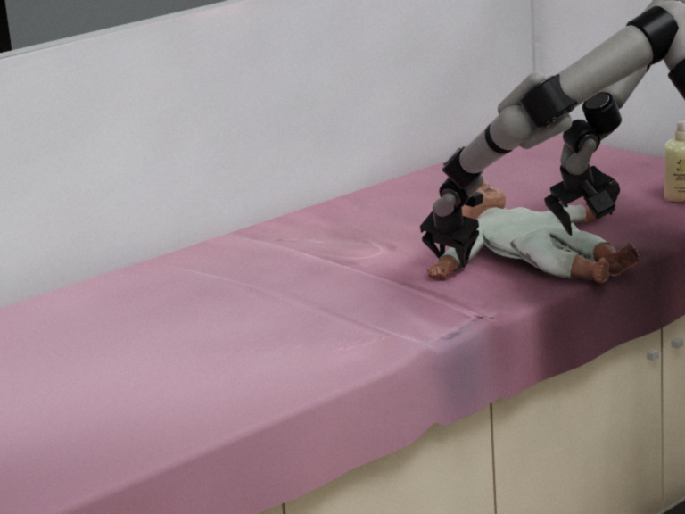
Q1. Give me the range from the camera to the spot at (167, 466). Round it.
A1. 259 centimetres.

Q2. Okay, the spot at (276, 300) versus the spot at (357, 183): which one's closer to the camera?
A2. The spot at (276, 300).

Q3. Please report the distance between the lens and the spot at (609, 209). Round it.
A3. 312 centimetres.

